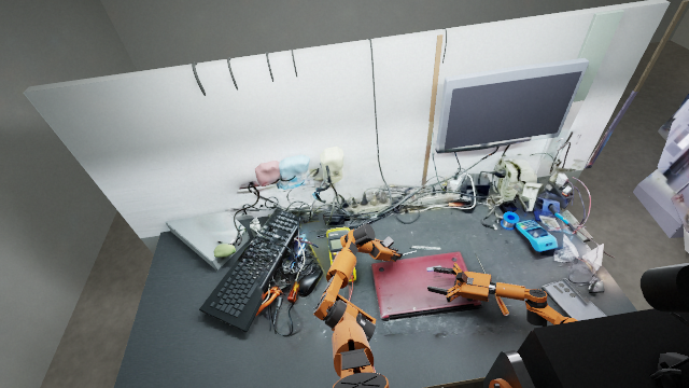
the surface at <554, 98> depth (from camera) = 125 centimeters
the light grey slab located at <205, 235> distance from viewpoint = 145 centimeters
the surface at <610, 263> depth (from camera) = 210 centimeters
